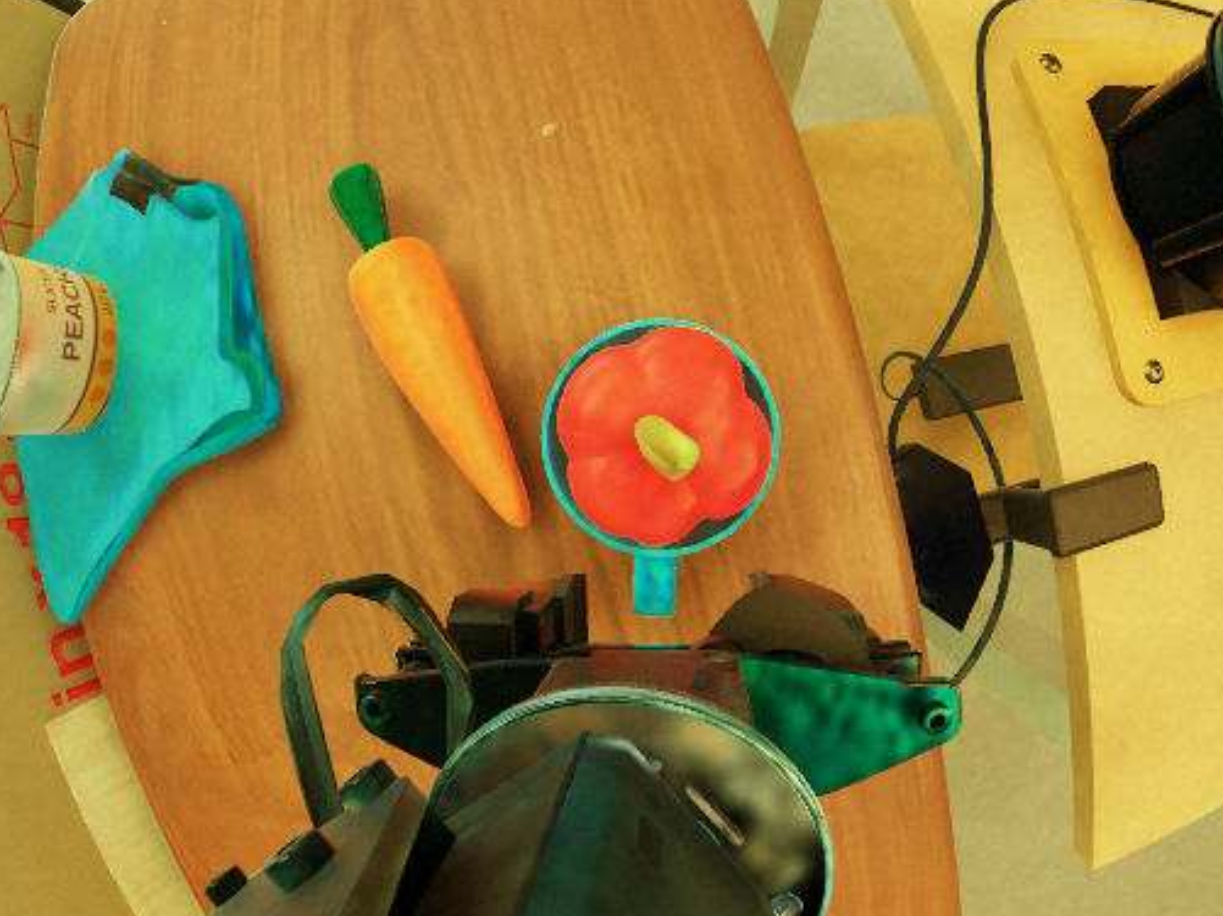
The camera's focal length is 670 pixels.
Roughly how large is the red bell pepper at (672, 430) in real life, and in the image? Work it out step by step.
True size ≈ 4.2 cm
Edges: (569, 478), (746, 396)
Apparent size = √((746 - 569)² + (478 - 396)²) = 195 px
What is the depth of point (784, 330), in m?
0.19
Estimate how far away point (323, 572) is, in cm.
20.1
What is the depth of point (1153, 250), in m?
0.17
